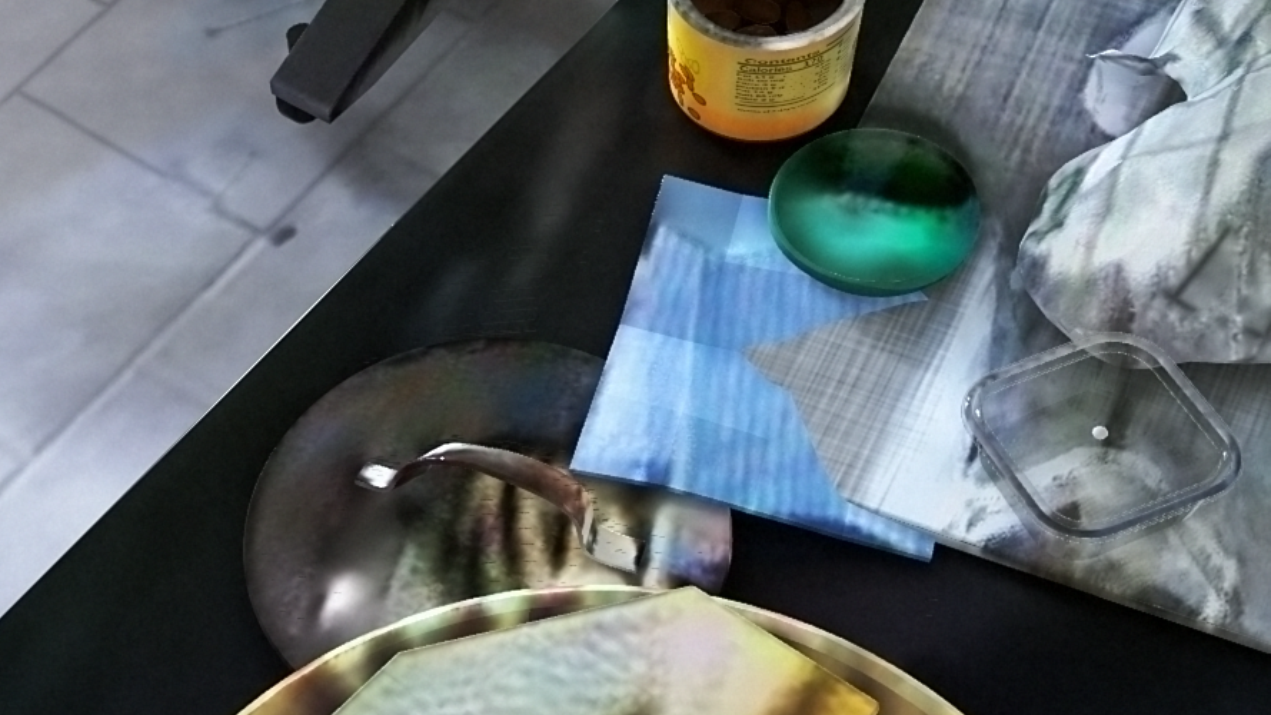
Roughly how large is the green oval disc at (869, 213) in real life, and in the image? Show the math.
Actual size ≈ 8.7 cm
Opposite edges: (767, 213), (978, 213)
Size in the image = 978 - 767 = 211 px
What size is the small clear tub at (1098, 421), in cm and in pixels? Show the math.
Actual size ≈ 8.3 cm
Opposite edges: (996, 488), (1200, 393)
Size in the image = sqrt((1200 - 996)^2 + (488 - 393)^2) = 225 px
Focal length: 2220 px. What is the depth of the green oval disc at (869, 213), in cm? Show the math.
Depth = focal length * actual size / size in the image = 2220 * 8.7 / 211 = 91.5 cm
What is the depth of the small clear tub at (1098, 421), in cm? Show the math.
Depth = focal length * actual size / size in the image = 2220 * 8.3 / 225 = 81.9 cm
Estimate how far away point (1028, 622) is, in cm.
83.6
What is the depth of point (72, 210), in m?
1.983
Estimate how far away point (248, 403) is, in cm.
92.4
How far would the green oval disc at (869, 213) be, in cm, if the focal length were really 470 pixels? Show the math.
Depth = focal length * actual size / size in the image = 470 * 8.7 / 211 = 19.4 cm
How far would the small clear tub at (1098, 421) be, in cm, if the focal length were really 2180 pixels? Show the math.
Depth = focal length * actual size / size in the image = 2180 * 8.3 / 225 = 80.4 cm
